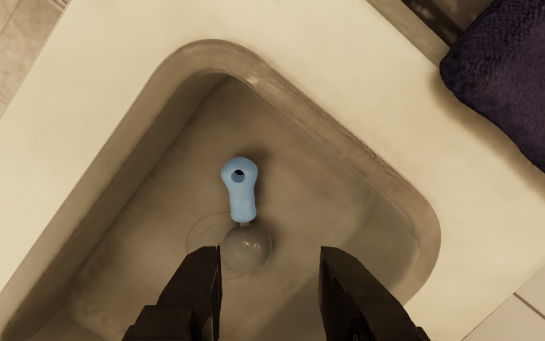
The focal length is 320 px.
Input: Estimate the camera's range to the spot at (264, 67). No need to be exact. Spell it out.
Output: Six inches
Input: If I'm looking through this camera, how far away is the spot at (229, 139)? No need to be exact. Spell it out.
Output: Nine inches
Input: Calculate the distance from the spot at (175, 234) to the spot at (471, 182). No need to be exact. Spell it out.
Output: Eight inches
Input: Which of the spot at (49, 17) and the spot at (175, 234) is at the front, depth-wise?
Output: The spot at (175, 234)
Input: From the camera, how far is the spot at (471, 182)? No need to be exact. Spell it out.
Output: Seven inches
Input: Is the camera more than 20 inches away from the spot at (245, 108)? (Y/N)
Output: N
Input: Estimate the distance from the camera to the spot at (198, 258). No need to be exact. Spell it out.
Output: Four inches
